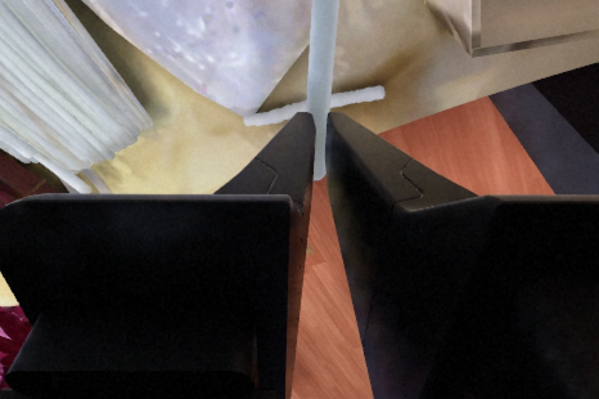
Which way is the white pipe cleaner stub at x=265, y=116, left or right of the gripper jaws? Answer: It's left for the white pipe cleaner stub at x=265, y=116.
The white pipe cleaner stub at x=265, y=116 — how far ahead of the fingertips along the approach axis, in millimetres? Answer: 95 millimetres or so.
